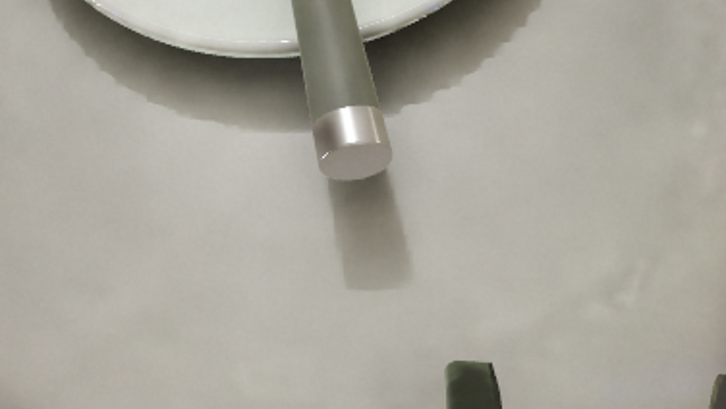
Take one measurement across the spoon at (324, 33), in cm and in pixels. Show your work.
Actual size ≈ 1.4 cm
Edges: (297, 40), (358, 25)
Size in pixels = √((358 - 297)² + (40 - 25)²) = 63 px
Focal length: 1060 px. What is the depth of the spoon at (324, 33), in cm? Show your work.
Distance = focal length × actual size / size in pixels = 1060 × 1.4 / 63 = 23.6 cm
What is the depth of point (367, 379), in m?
0.232
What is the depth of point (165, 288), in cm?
24.1
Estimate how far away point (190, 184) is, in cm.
24.9
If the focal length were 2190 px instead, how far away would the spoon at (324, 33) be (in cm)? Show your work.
Distance = focal length × actual size / size in pixels = 2190 × 1.4 / 63 = 48.7 cm
